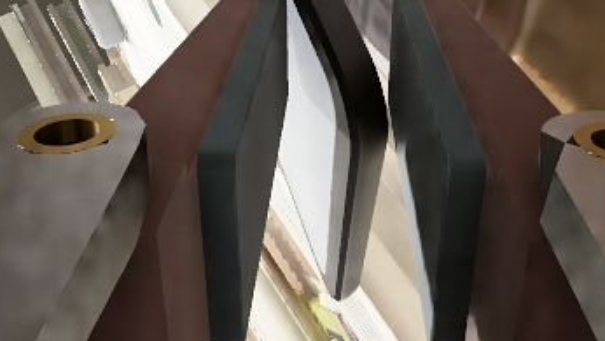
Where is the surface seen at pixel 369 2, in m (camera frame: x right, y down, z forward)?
(0.017, -0.042, 0.171)

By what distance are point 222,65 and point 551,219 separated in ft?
0.130

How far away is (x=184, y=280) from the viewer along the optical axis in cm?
5.0

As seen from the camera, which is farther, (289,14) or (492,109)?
(289,14)

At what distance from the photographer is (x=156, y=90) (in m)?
0.063

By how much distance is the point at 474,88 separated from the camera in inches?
2.49

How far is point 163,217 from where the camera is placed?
4.4 cm

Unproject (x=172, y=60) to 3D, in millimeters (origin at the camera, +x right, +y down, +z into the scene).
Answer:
(-13, -11, 70)

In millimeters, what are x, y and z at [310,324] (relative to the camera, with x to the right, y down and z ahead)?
(6, 118, 537)

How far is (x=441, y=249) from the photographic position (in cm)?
5.6

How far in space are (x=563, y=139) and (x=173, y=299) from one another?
28 millimetres

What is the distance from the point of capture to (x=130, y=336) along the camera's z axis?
0.147 feet

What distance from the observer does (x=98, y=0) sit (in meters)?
0.699

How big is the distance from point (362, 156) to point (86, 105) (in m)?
0.053

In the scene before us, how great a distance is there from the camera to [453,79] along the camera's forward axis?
6.8cm

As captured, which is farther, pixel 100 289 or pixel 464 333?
pixel 464 333

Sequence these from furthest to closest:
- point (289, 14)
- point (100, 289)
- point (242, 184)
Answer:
1. point (289, 14)
2. point (242, 184)
3. point (100, 289)

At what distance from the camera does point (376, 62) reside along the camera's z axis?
18.5 centimetres

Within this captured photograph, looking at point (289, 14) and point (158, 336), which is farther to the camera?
point (289, 14)

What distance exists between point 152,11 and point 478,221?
0.278 meters

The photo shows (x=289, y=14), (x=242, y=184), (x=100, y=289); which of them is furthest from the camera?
(x=289, y=14)

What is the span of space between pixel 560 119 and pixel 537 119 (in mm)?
12
